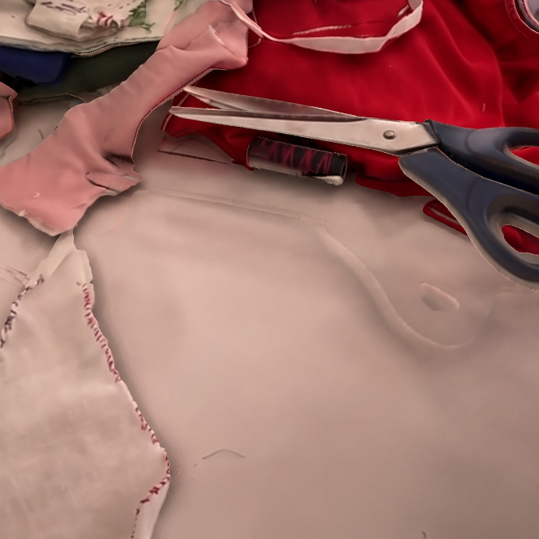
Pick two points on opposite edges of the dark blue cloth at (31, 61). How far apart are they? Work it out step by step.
Physical size ≈ 1.8 cm
Edges: (29, 80), (33, 50)
Size in the image = √((33 − 29)² + (80 − 50)²) = 30 px
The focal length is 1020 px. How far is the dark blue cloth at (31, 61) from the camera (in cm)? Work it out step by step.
Distance = focal length × physical size ÷ size in the image = 1020 × 1.8 ÷ 30 = 61.2 cm
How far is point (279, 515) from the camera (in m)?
0.44
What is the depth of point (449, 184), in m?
0.48
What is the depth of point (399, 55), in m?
0.59
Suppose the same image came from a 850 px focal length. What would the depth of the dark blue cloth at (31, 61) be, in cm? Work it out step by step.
Distance = focal length × physical size ÷ size in the image = 850 × 1.8 ÷ 30 = 51.0 cm
